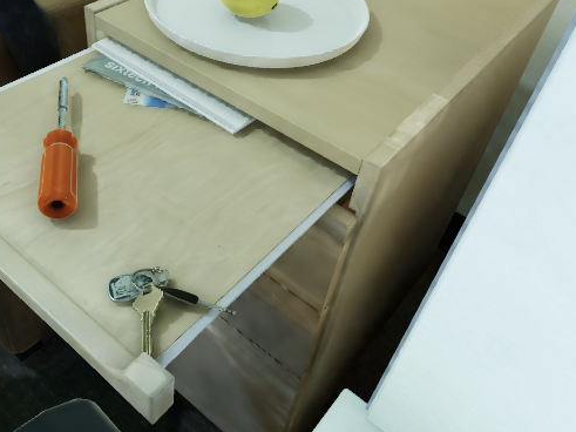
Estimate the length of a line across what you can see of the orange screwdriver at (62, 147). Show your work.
Actual size ≈ 2.9 cm
Edge pixels: (43, 147), (77, 148)
Size in pixels = √((77 - 43)² + (148 - 147)²) = 34 px
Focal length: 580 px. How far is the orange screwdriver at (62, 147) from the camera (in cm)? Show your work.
Distance from the camera = focal length × actual size / size in pixels = 580 × 2.9 / 34 = 49.5 cm
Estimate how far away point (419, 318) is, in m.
0.230
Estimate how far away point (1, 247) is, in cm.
44.2
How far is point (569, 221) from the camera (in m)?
0.170
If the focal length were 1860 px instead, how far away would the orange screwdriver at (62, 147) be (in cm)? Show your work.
Distance from the camera = focal length × actual size / size in pixels = 1860 × 2.9 / 34 = 158.6 cm
